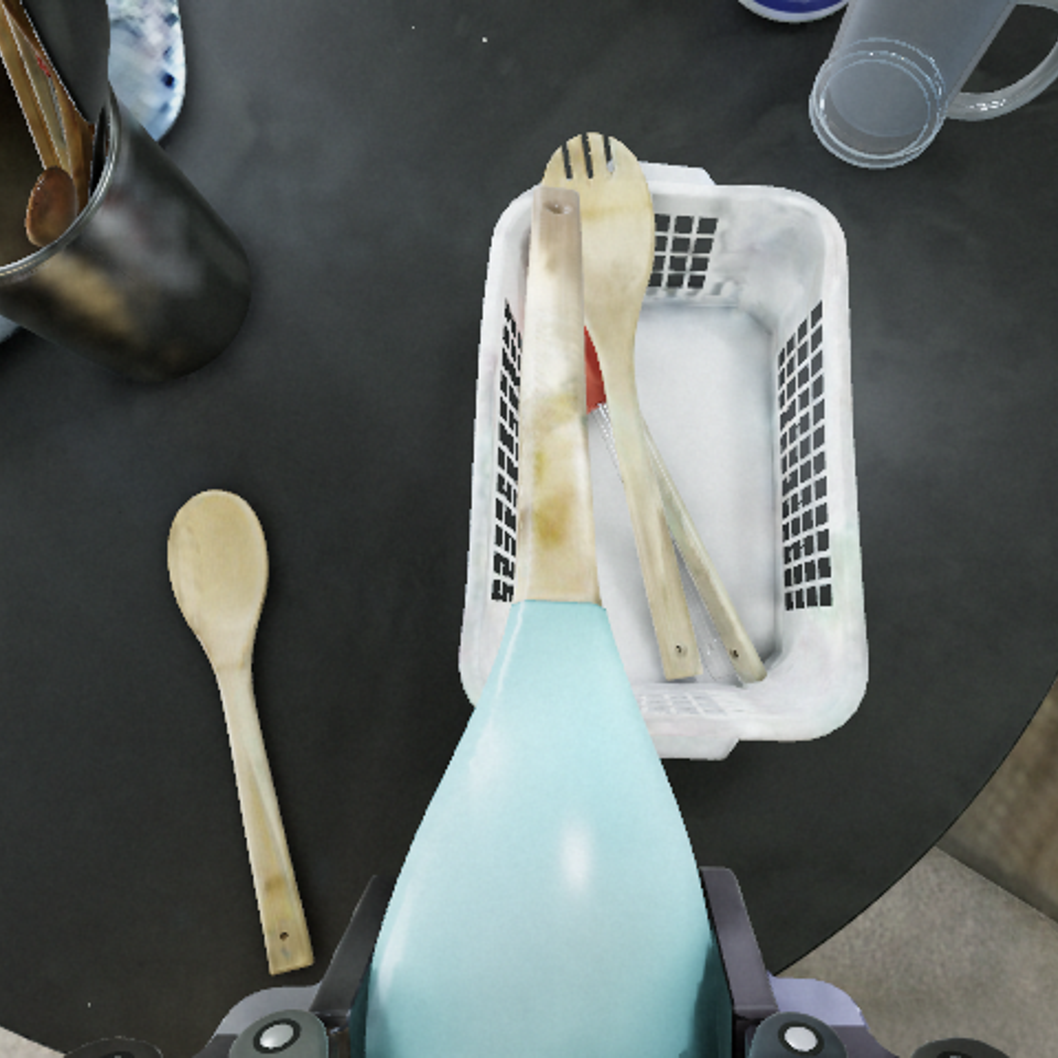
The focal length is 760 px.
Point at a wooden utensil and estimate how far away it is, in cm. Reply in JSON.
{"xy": [605, 206], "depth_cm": 41.0}
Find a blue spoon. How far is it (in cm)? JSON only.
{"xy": [609, 920], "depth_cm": 11.2}
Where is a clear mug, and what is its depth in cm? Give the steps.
Pixel: (860, 115)
Opposite edges: (813, 83), (1048, 83)
Apparent span = 1048 − 813 = 235 px
Physical span ≈ 14.2 cm
Depth = focal length × physical span / apparent span = 760 × 14.2 / 235 = 45.9 cm
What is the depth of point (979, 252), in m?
0.521
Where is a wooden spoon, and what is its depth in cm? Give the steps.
Pixel: (228, 560)
Opposite edges: (209, 491), (269, 969)
Apparent span = √((269 − 209)² + (969 − 491)²) = 482 px
Physical span ≈ 29.3 cm
Depth = focal length × physical span / apparent span = 760 × 29.3 / 482 = 46.2 cm
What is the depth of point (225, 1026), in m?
0.108
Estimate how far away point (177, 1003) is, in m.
0.459
